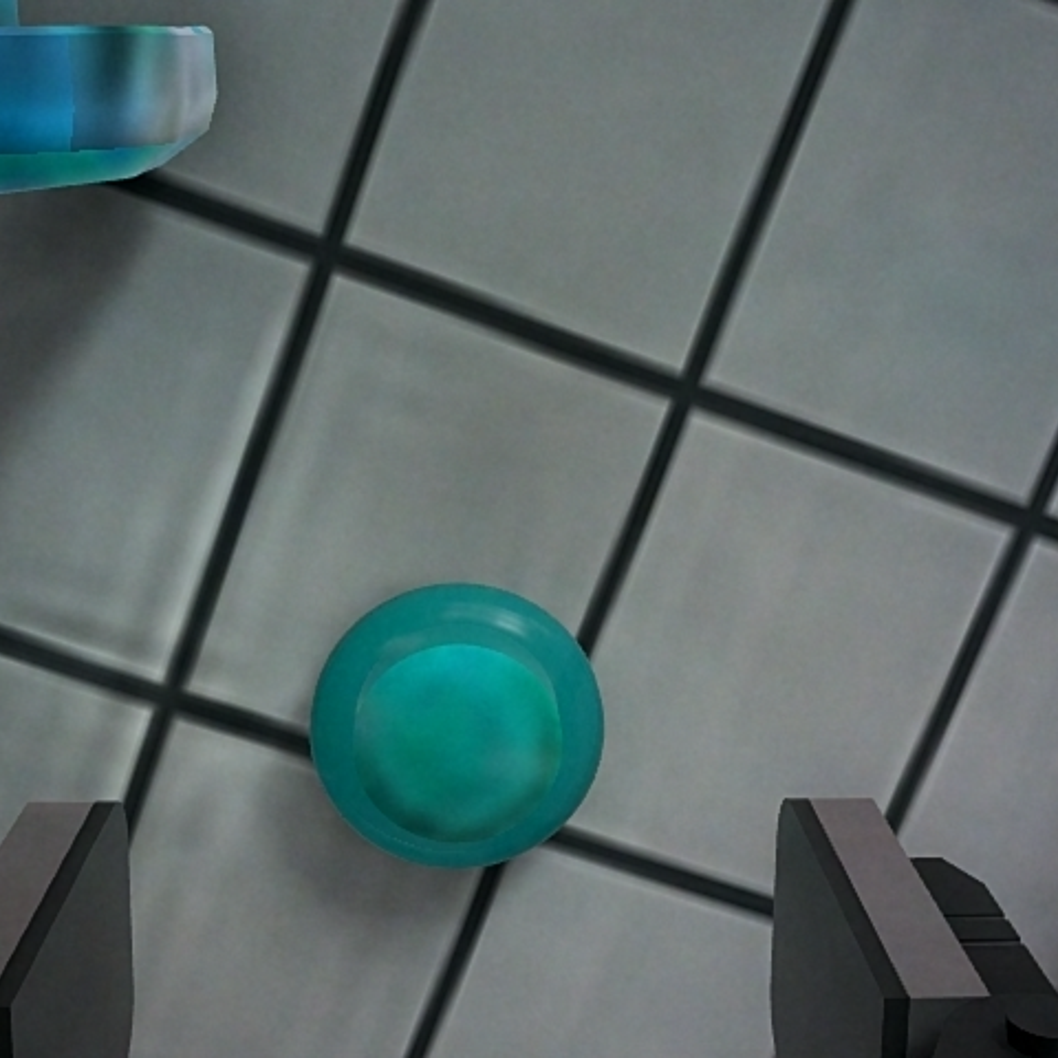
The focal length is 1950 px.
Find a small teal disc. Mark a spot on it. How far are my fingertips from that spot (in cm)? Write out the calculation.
Where the fingertips would meet: pixel (454, 931), depth ~ 15.2 cm
Small teal disc: pixel (514, 752), depth ~ 18.9 cm
Forward = object depth - fingertip depth = 18.9 - 15.2 = 3.7 cm
Right of the fingertips ~ 0.4 cm
Down from the fingertips ~ -1.0 cm
Distance = sqrt(forward**2 + right**2 + down**2) = sqrt(3.7**2 + 0.4**2 + (-1.0)**2) = 3.9 cm
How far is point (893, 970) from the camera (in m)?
0.122
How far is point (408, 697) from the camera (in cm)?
18.7
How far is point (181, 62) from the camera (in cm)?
15.8
